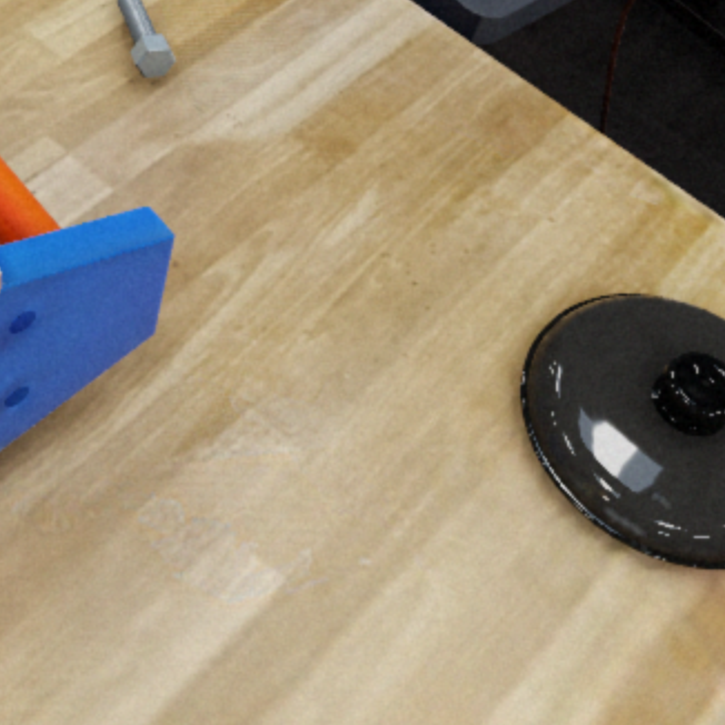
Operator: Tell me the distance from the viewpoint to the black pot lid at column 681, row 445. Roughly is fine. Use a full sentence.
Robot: The depth of the black pot lid at column 681, row 445 is 53 cm.
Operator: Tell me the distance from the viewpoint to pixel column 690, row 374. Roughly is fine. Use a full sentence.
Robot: The depth of pixel column 690, row 374 is 53 cm.
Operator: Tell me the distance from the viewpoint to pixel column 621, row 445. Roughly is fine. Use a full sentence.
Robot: The depth of pixel column 621, row 445 is 52 cm.
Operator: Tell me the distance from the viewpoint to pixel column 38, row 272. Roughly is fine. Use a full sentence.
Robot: The depth of pixel column 38, row 272 is 40 cm.
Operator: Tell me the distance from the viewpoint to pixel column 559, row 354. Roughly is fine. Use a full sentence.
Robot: The depth of pixel column 559, row 354 is 54 cm.
